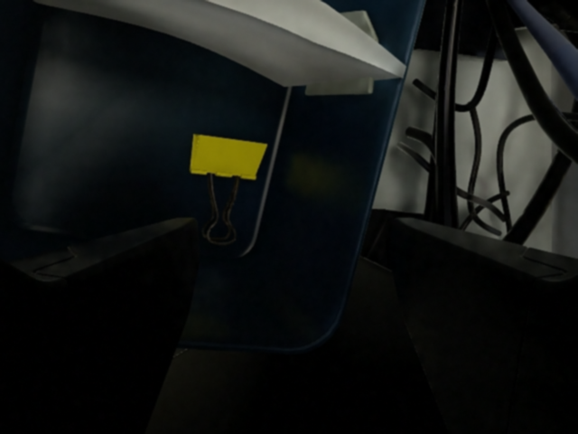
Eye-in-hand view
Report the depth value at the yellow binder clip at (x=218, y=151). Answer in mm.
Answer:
Around 232 millimetres.
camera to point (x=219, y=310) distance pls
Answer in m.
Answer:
I'd estimate 0.18 metres.
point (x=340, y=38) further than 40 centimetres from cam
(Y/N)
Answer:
N
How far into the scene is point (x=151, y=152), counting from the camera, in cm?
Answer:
Maybe 23 centimetres.
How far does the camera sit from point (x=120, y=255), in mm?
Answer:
About 66 millimetres.
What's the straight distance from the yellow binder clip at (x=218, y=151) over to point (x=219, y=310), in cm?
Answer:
It comes to 8 centimetres.
